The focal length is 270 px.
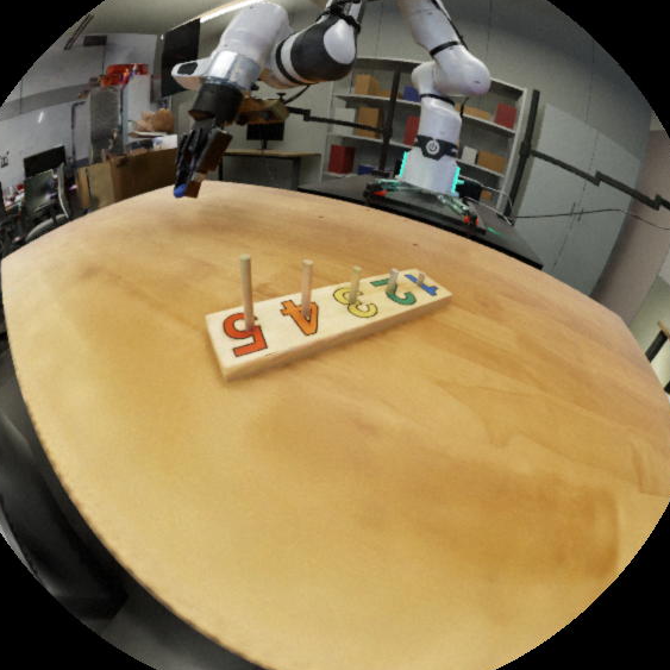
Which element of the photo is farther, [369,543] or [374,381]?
[374,381]

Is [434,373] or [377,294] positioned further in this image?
[377,294]

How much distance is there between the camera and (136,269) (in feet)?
0.747

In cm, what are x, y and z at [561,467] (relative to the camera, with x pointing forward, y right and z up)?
(12.2, 15.5, -9.3)

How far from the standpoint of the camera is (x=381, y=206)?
533mm

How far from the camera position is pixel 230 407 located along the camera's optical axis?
0.137 meters

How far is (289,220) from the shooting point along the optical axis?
37.7cm

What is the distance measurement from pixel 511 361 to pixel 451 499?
0.464 feet

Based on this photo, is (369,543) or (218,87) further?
(218,87)

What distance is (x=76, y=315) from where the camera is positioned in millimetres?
161

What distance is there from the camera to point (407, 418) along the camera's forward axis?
0.148 m

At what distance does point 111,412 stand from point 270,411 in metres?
0.099

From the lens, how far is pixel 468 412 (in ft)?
0.508

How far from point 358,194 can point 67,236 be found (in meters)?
0.653

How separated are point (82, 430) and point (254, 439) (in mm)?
107

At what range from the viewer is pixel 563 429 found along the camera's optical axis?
14.6 cm

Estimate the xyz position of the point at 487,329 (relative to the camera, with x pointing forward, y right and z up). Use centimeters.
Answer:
(23.0, 14.7, 0.4)
